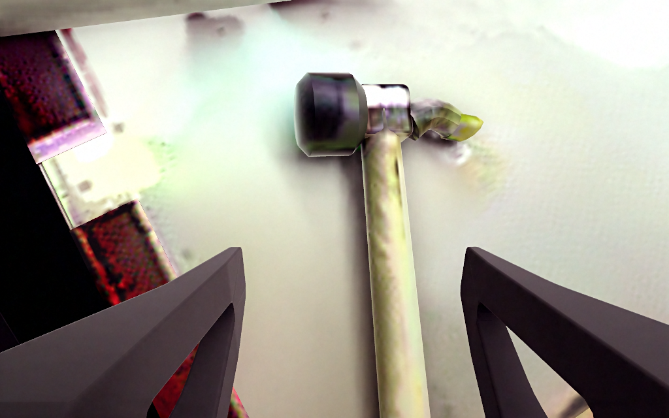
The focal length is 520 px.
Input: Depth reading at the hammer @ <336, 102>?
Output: The depth of the hammer @ <336, 102> is 20.2 centimetres.
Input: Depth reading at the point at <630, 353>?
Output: The depth of the point at <630, 353> is 6.2 centimetres.
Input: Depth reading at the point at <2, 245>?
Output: The depth of the point at <2, 245> is 72.7 centimetres.
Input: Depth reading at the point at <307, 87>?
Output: The depth of the point at <307, 87> is 20.3 centimetres.
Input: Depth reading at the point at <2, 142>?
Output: The depth of the point at <2, 142> is 87.2 centimetres.
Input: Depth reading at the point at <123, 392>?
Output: The depth of the point at <123, 392> is 6.1 centimetres.
